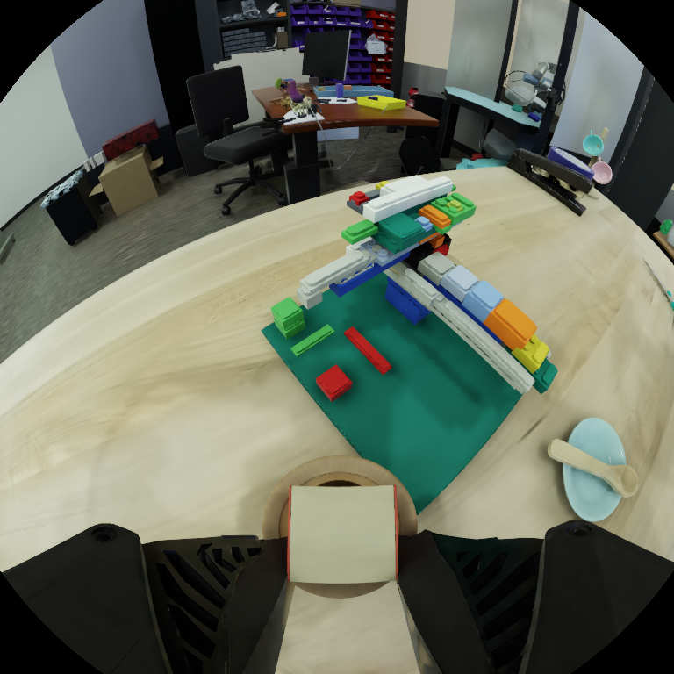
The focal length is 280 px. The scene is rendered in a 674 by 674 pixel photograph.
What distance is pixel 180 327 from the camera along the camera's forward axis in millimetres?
204

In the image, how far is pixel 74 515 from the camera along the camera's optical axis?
114mm

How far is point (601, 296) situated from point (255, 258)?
15.31 inches

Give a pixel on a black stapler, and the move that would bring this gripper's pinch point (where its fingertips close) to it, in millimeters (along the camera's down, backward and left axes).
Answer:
[579,185], offset (-321, -220, -405)

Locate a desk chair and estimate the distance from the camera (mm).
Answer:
[247, 147], 1396 mm

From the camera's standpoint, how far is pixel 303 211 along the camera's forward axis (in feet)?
0.94

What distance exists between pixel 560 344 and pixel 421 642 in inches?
9.85

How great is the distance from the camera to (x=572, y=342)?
19.5 centimetres

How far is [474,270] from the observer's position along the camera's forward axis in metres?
0.24

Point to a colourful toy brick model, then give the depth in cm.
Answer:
[431, 361], 18.3 cm

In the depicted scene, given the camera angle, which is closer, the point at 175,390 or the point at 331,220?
the point at 175,390

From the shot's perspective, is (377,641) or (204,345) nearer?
(377,641)

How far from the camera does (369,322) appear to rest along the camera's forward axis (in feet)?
0.66

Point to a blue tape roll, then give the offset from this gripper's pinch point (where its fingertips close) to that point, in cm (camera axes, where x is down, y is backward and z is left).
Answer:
[554, 154], offset (-40.0, -25.1, -39.6)

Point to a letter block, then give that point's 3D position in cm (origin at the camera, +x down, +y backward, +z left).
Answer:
(363, 523), at (5.1, -6.5, -0.7)

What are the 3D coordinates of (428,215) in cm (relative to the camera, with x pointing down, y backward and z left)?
(-6.1, -12.8, -4.6)

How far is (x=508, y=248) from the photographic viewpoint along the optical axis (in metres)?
0.26

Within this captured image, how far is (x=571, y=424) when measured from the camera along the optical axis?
15.6cm

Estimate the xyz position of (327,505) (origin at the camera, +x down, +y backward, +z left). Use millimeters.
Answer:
(46, -68, 3)

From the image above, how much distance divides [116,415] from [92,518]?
8.4 centimetres

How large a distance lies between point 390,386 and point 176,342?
162mm

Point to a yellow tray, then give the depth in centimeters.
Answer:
[365,101], 94.8 centimeters

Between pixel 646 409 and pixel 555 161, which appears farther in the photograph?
pixel 555 161
